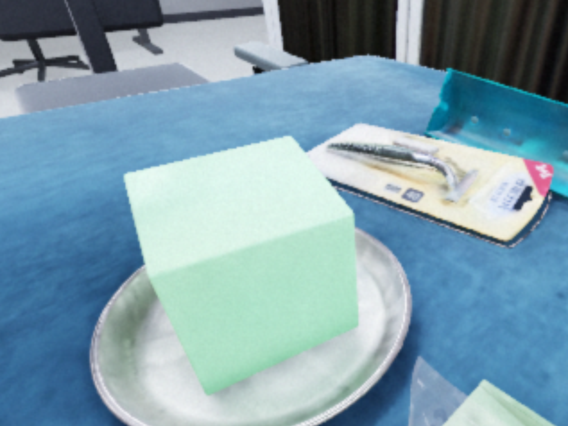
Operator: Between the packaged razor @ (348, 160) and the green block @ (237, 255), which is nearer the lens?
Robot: green block
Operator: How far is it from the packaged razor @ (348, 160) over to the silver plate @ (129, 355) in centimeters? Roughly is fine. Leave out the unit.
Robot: 20
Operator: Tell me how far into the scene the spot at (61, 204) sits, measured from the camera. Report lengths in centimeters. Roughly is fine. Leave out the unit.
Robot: 33
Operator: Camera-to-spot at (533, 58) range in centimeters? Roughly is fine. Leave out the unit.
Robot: 47
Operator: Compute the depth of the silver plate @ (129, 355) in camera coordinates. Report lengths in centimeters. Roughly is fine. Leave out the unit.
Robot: 20
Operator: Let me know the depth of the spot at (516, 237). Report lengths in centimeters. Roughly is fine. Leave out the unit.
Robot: 23
